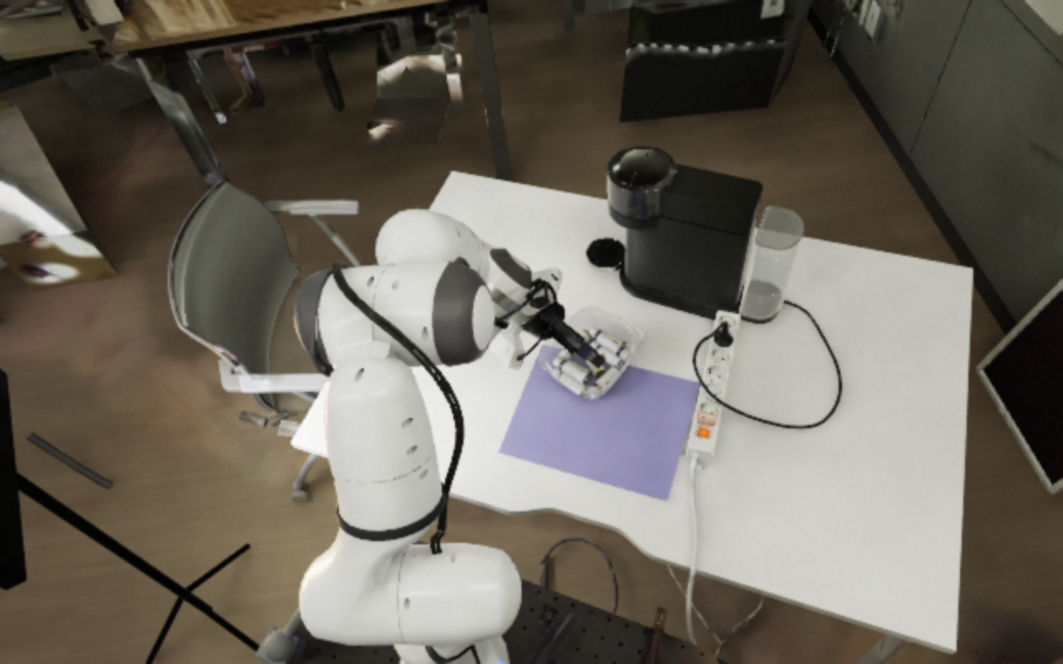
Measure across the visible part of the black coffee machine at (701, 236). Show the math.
Physical size ≈ 26.3 cm
Edges: (613, 220), (750, 246)
Size in pixels = sqrt((750 - 613)^2 + (246 - 220)^2) = 139 px
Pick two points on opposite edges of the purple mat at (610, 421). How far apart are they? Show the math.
Physical size ≈ 32.6 cm
Edges: (521, 396), (684, 442)
Size in pixels = sqrt((684 - 521)^2 + (442 - 396)^2) = 169 px
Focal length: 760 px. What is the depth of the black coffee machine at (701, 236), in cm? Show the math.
Depth = focal length * physical size / size in pixels = 760 * 26.3 / 139 = 143.8 cm
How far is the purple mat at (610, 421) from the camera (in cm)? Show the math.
Depth = focal length * physical size / size in pixels = 760 * 32.6 / 169 = 146.6 cm
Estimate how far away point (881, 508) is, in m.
1.314
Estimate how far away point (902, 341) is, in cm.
150.8
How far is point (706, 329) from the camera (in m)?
1.566
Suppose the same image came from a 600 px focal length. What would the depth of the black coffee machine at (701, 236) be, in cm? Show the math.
Depth = focal length * physical size / size in pixels = 600 * 26.3 / 139 = 113.5 cm
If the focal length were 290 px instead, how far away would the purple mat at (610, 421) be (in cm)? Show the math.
Depth = focal length * physical size / size in pixels = 290 * 32.6 / 169 = 55.9 cm
